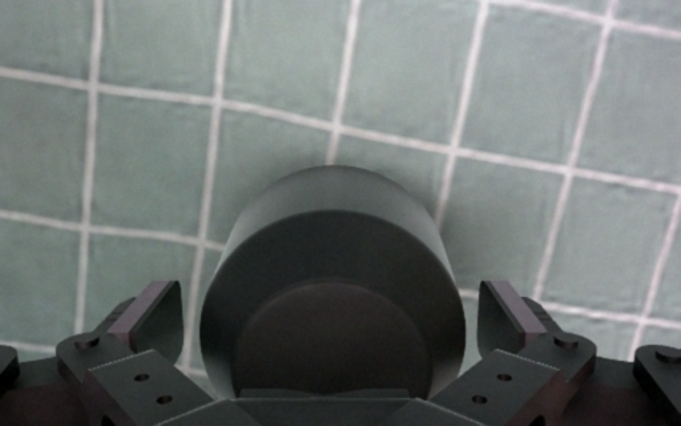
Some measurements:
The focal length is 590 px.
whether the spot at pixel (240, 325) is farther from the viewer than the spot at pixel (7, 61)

no

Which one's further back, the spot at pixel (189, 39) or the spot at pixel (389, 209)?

the spot at pixel (189, 39)

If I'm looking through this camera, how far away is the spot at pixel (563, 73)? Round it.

19 cm

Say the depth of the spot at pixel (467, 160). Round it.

19 cm

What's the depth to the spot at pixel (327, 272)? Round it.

13 cm

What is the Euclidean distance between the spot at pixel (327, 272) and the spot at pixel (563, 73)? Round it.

11 cm

